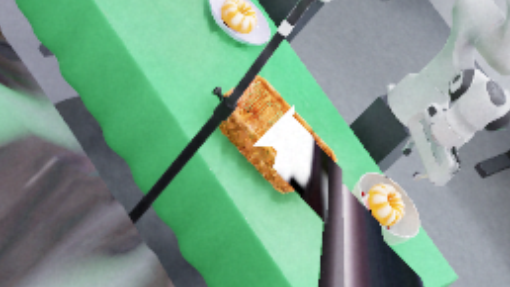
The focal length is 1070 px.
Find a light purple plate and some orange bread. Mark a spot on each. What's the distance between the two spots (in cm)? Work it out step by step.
Light purple plate: at (261, 24), depth ≈ 298.0 cm
Orange bread: at (244, 12), depth ≈ 292.9 cm
Offset across the image ≈ 5.2 cm
Depth offset = 298.0 - 292.9 = 5.1 cm
Distance = √(offset across the image² + depth offset²) = √(5.2² + 5.1²) = 7.3 cm
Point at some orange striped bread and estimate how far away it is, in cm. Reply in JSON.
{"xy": [382, 206], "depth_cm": 271.4}
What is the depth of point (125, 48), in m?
2.574
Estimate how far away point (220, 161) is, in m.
2.547
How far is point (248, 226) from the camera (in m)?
2.483
